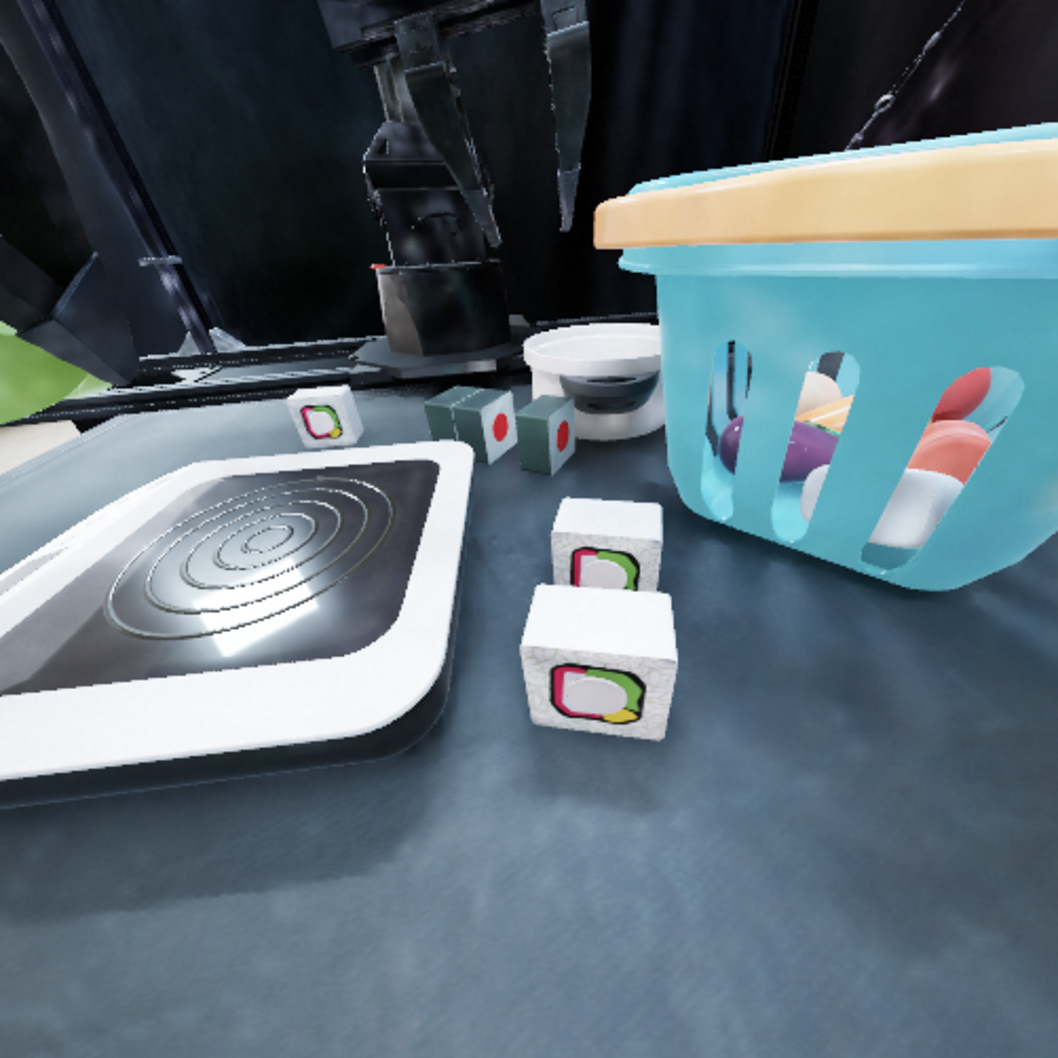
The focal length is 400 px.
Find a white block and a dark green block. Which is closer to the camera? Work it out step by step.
White block: pixel (313, 421), depth ≈ 28.6 cm
Dark green block: pixel (545, 444), depth ≈ 23.1 cm
Depths: 23.1 < 28.6
Closer to the camera: dark green block
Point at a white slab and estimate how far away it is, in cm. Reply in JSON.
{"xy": [338, 615], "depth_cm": 11.5}
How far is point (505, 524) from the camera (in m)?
0.20
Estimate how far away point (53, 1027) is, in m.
0.08
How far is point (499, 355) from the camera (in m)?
0.38
